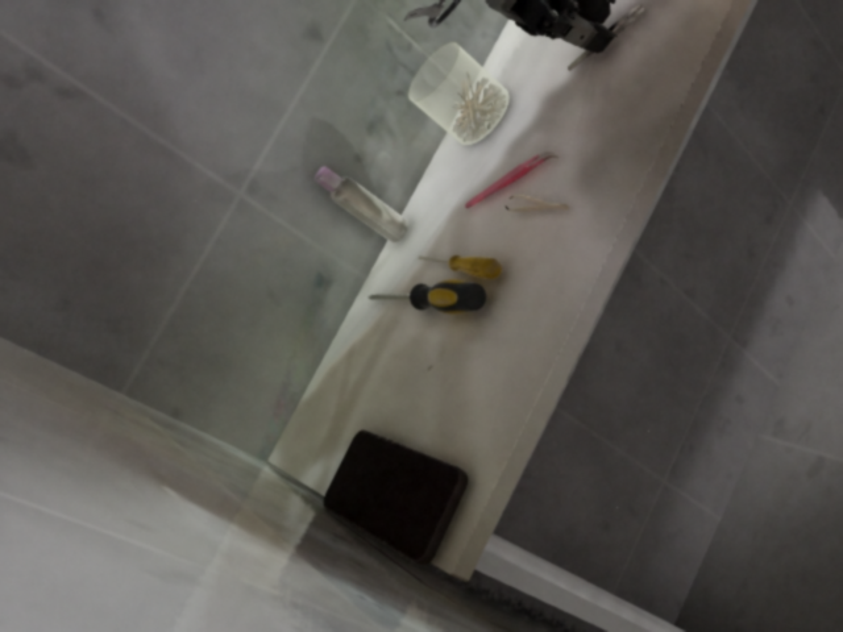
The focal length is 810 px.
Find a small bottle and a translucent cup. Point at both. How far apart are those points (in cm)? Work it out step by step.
Small bottle: pixel (382, 224), depth ~ 86.3 cm
Translucent cup: pixel (459, 87), depth ~ 81.5 cm
Offset in the image plane ~ 15.4 cm
Depth offset = 86.3 - 81.5 = 4.8 cm
Distance = sqrt(offset in the image plane**2 + depth offset**2) = sqrt(15.4**2 + 4.8**2) = 16.1 cm
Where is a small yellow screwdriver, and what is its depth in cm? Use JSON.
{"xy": [477, 266], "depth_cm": 70.9}
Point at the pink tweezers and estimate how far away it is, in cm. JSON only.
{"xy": [511, 178], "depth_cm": 77.1}
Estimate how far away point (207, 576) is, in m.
0.312
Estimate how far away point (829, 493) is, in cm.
123.4
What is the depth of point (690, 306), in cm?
122.5
